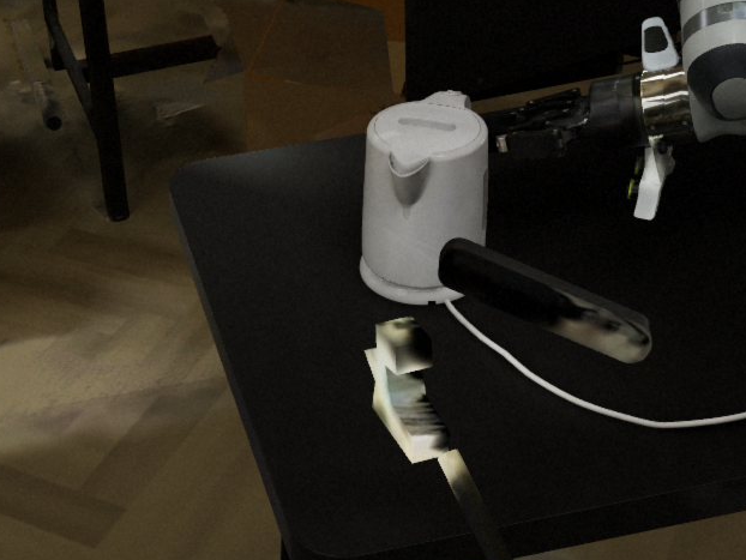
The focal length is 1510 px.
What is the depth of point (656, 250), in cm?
166.1
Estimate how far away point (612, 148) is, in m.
1.583
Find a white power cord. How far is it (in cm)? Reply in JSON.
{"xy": [524, 371], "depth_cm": 151.0}
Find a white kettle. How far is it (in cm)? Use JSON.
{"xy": [408, 160], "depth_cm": 150.3}
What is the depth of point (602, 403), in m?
1.474
